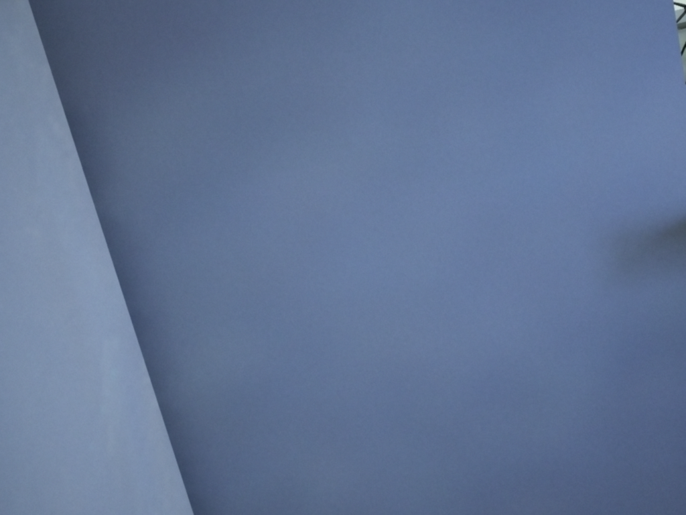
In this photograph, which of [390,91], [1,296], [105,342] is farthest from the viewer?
[390,91]

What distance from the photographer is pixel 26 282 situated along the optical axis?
4.471 feet

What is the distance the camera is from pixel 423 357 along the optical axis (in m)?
1.920

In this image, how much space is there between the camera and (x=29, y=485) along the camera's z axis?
1202 mm

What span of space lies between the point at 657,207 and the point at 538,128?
21.2 centimetres

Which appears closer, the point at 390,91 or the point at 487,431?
the point at 390,91

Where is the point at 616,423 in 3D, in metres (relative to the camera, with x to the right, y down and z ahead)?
(0.411, 0.249, 1.978)

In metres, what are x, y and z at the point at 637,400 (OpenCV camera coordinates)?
(0.440, 0.214, 1.967)

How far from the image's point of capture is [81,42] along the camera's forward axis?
1.732m

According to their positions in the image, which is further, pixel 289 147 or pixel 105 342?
pixel 289 147

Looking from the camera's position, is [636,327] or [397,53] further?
[636,327]

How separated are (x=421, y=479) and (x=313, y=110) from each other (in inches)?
23.37

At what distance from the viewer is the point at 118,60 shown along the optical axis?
1.744m

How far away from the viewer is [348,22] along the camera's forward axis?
174.6 centimetres

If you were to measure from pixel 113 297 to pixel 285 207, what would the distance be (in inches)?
10.43

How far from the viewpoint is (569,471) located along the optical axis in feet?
6.563

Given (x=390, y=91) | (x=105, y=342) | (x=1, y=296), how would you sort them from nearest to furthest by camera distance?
(x=1, y=296)
(x=105, y=342)
(x=390, y=91)

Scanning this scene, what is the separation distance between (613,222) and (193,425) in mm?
675

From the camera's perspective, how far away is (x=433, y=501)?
2.003m

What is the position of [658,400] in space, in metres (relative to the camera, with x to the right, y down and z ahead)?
(0.472, 0.214, 1.969)

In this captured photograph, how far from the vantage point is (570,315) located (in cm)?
191.2

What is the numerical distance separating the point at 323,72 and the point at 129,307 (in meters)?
0.433

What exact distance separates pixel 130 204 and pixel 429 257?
0.424 metres
